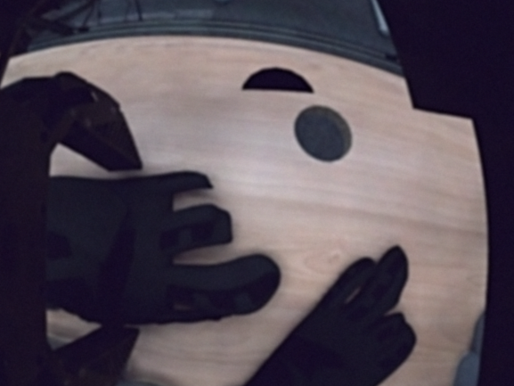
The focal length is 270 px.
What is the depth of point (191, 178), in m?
0.180
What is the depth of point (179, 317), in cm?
16.8
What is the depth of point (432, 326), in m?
0.192
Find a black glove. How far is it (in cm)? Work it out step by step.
Position in the image: (88, 223)
Opposite edges: (159, 173), (165, 324)
Span in the image = √((165 - 159)² + (324 - 173)²) = 151 px
Physical span ≈ 10.2 cm
Depth = focal length · physical span / span in the image = 270 · 10.2 / 151 = 18.2 cm
